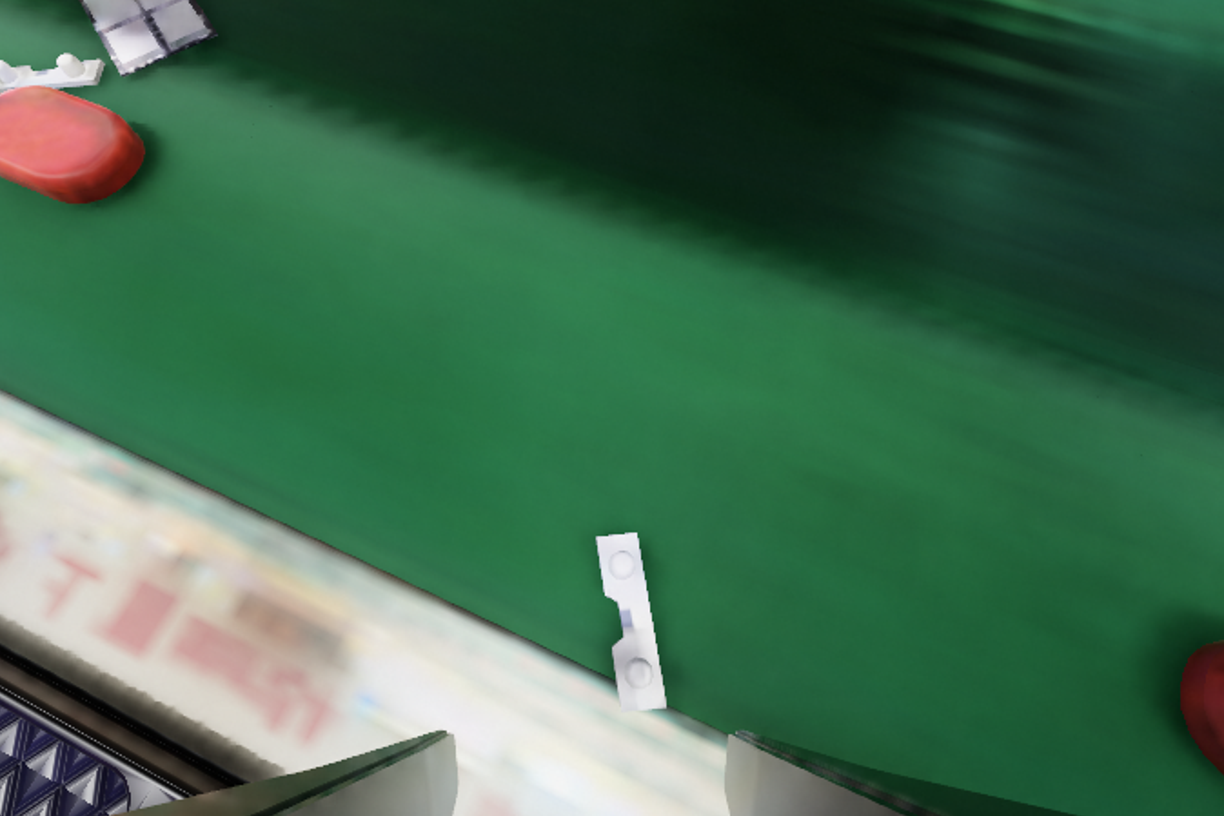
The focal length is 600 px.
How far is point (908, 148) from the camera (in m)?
0.210
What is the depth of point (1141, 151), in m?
0.207
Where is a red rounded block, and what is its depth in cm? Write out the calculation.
Location: (48, 131)
Edge pixels: (36, 191), (74, 96)
Apparent size = sqrt((74 - 36)^2 + (191 - 96)^2) = 102 px
True size ≈ 3.6 cm
Depth = focal length * true size / apparent size = 600 * 3.6 / 102 = 21.2 cm
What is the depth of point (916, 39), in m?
0.230
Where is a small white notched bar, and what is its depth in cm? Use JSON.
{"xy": [618, 573], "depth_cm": 14.9}
